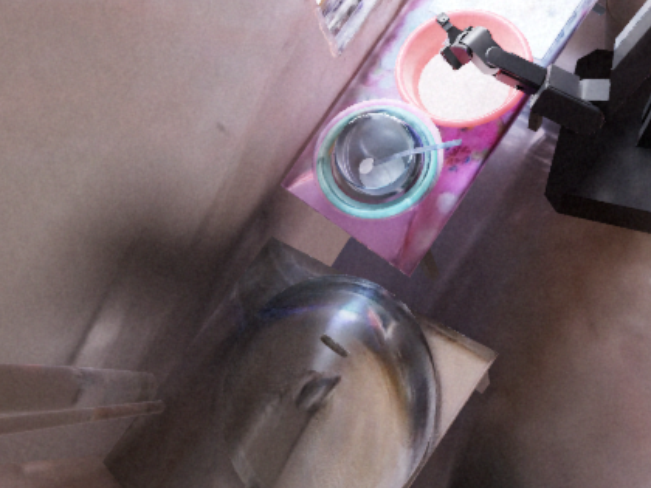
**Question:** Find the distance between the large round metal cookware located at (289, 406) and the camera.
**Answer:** approx. 141 centimeters

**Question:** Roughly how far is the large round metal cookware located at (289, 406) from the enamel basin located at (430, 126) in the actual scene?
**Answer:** approx. 79 centimeters

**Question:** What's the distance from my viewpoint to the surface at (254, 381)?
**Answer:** approx. 151 centimeters

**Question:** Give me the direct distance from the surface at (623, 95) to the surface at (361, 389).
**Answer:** approx. 91 centimeters

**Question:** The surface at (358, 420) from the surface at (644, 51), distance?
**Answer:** approx. 104 centimeters

